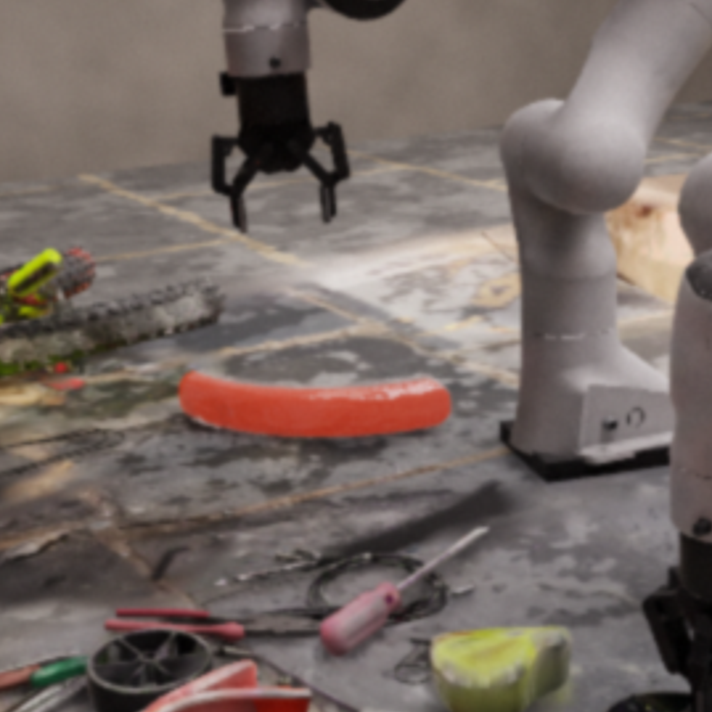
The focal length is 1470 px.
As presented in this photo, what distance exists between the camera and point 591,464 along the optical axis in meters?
1.681

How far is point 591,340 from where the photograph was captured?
167.8 centimetres

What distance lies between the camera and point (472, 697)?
113.7 cm

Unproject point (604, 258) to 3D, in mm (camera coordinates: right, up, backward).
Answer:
(279, 108, -1674)

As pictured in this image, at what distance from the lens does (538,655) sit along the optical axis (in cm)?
116.1

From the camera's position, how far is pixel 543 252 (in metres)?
1.675

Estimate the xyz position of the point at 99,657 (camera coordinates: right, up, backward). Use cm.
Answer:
(-21.8, -25.5, -122.8)

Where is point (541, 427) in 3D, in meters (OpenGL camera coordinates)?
(0.215, -0.083, -1.706)

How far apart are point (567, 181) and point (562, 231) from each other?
0.135 metres

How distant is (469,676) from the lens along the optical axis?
1.139 meters

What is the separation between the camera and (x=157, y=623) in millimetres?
1319

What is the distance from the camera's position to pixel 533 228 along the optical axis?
1.697 meters

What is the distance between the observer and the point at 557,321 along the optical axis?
167.3 centimetres
